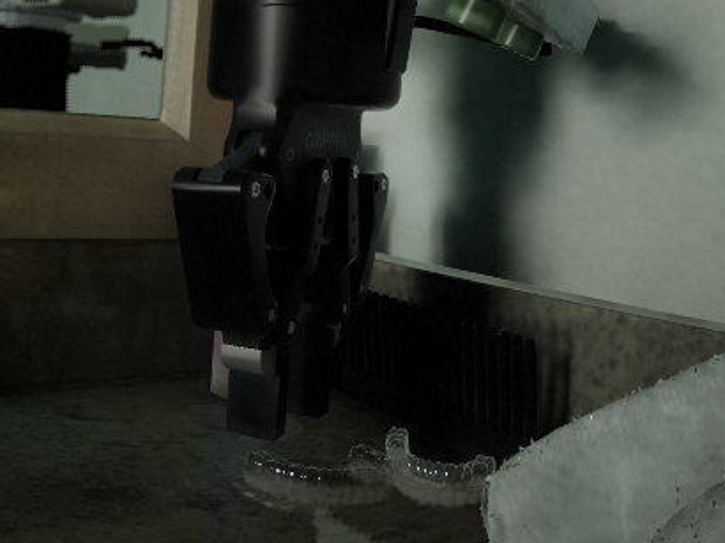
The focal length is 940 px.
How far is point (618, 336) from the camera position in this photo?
1.251 feet

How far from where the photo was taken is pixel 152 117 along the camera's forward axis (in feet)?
1.601

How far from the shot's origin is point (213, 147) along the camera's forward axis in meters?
0.499

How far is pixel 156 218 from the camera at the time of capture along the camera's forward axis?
19.00 inches

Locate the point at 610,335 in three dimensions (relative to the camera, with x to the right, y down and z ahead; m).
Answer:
(0.104, 0.028, 0.384)

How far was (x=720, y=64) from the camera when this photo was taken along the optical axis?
35.8cm

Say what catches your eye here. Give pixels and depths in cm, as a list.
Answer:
- clear aligner (379, 474): 37.7 cm

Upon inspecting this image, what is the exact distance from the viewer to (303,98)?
31.9 cm

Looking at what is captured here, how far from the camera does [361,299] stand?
398 mm

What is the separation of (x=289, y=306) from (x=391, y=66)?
0.093 m

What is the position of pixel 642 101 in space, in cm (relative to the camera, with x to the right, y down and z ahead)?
(12.2, -7.0, 38.8)

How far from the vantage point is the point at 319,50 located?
31.5 centimetres
